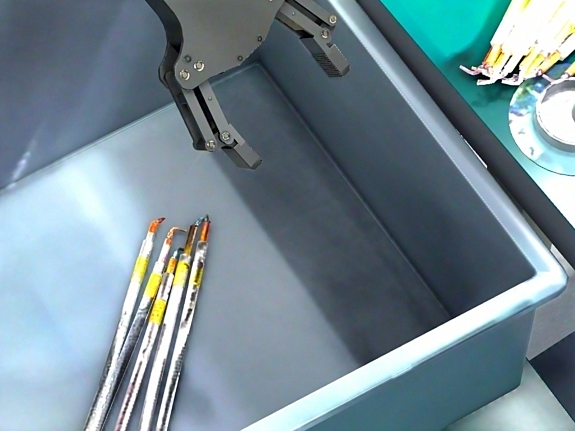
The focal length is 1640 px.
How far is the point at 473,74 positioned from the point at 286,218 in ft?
0.952

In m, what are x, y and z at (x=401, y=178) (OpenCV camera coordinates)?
(0.080, -0.026, 1.149)

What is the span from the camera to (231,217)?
126.7cm

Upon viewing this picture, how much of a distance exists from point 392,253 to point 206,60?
0.374 meters

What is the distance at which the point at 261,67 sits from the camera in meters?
1.324

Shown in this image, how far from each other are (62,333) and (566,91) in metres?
0.437

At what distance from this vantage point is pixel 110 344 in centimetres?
122.5

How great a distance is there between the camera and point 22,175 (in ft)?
4.217

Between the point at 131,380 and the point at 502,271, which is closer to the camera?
the point at 502,271

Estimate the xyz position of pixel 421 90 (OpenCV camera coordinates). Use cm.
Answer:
(8.6, -8.1, 105.5)

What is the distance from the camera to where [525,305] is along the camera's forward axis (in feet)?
3.240

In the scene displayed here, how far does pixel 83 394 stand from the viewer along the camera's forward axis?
1.208 metres

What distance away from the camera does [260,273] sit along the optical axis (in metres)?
1.245

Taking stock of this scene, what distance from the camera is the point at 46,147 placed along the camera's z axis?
1.278 metres

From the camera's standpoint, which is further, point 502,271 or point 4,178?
point 4,178

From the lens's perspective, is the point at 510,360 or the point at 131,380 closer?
the point at 510,360

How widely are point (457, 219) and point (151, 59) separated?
31.2cm
